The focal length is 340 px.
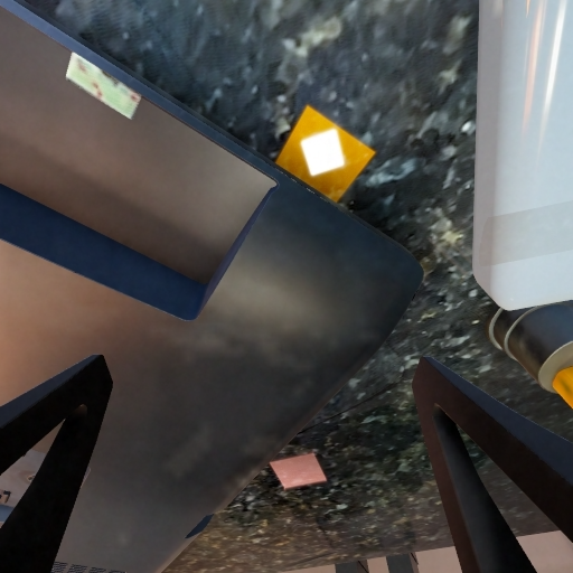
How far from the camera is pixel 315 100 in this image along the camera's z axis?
5.59 inches

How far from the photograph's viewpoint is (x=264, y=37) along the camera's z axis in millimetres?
131

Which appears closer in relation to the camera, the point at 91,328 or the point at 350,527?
the point at 91,328

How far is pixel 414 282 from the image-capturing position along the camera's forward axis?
0.535 ft

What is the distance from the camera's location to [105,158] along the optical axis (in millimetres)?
137

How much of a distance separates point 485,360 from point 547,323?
0.06 m

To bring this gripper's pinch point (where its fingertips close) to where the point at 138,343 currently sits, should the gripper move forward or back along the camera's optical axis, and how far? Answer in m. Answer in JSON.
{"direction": "forward", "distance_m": 0.037}

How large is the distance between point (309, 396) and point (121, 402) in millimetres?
93

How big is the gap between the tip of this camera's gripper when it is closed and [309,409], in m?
0.08

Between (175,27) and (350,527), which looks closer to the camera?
(175,27)

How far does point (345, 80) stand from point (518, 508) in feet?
1.24

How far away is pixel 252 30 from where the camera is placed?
0.427 feet

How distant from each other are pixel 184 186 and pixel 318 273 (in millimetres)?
68

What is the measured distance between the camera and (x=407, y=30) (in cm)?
13.0

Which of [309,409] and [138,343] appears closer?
[138,343]

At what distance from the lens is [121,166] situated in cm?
13.9

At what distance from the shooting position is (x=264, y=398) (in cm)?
16.9

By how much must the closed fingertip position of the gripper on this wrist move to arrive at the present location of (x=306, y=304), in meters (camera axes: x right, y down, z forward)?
(0.016, -0.019, 0.037)

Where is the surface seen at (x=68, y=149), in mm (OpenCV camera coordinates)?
(-88, -55, 136)

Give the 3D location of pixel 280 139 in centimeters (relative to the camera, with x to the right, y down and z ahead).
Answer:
(-0.3, -6.6, 14.9)

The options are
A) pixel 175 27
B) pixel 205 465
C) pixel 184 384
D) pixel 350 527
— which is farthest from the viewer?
pixel 350 527

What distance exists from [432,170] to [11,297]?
187 mm

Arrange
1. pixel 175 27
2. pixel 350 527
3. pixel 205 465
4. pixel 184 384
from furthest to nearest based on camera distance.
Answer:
pixel 350 527
pixel 205 465
pixel 184 384
pixel 175 27

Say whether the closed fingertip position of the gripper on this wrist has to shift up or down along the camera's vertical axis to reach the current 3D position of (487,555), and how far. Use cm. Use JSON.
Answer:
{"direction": "down", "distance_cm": 3.7}

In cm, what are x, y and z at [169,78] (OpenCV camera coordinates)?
(-4.8, -8.5, 13.8)

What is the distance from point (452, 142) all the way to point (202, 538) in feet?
1.28

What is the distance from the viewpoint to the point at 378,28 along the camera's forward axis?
0.13 meters
